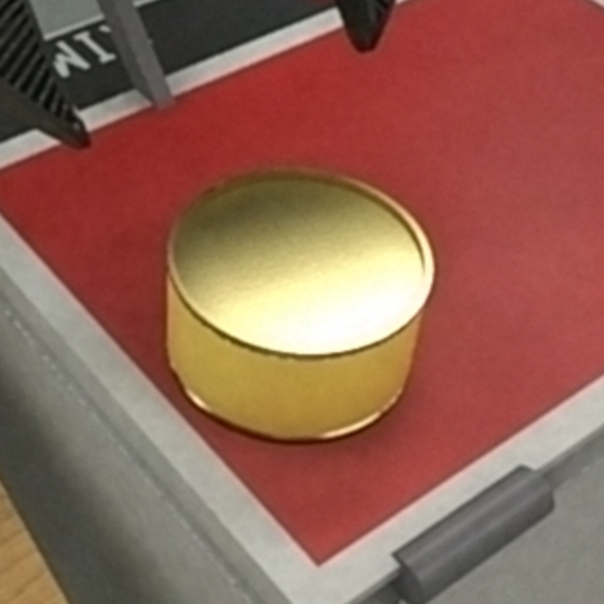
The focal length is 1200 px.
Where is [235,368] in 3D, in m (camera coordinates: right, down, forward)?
(-0.018, 0.018, 0.326)

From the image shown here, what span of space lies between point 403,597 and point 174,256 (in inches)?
4.37

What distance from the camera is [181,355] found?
343mm

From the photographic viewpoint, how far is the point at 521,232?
0.415 meters

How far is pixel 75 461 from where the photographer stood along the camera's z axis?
39.6cm

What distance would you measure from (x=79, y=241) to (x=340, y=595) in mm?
150

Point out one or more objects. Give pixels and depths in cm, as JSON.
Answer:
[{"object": "gold tin", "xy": [248, 263], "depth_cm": 34.0}]

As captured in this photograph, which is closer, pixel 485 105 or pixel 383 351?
pixel 383 351

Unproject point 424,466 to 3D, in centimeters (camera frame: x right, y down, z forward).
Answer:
(3.4, 4.6, 34.3)

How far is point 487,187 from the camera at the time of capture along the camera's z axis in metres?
0.430

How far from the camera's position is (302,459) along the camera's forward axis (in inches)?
13.42

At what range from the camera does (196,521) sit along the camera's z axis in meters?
0.339

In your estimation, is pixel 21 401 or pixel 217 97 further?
pixel 217 97

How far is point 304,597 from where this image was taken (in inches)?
12.24

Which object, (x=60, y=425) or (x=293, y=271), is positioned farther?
(x=60, y=425)

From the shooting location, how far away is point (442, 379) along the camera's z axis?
14.41 inches

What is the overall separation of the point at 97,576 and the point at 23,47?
0.210 metres

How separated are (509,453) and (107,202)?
15.9 cm
